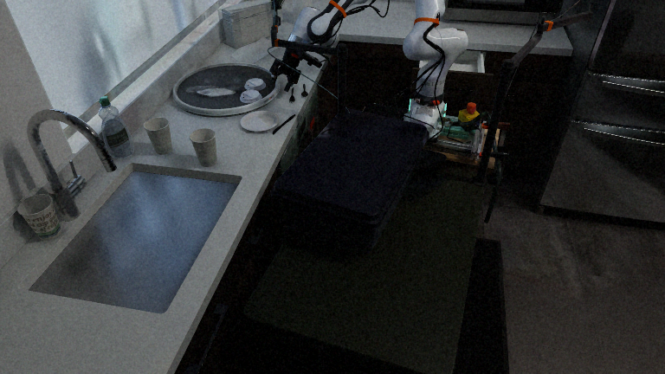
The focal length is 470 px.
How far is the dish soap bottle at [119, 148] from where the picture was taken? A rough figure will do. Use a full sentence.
The dish soap bottle at [119, 148] has a depth from the camera of 5 ft.

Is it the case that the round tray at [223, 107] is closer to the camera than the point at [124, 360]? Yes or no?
No.

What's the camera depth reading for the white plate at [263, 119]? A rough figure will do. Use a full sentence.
The range from the camera to the white plate at [263, 119] is 6 ft.

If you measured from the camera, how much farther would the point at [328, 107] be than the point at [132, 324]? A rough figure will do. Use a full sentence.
The range offset of the point at [328, 107] beyond the point at [132, 324] is 5 ft.

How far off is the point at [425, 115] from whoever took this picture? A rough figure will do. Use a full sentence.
In this image, the depth of the point at [425, 115] is roughly 6 ft.

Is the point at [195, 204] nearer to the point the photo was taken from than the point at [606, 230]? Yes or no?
Yes.

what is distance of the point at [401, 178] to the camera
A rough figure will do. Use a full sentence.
The point at [401, 178] has a depth from the camera of 5 ft.

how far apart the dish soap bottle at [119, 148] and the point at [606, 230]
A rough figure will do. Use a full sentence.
Taking depth into account, the dish soap bottle at [119, 148] and the point at [606, 230] are 8 ft apart.

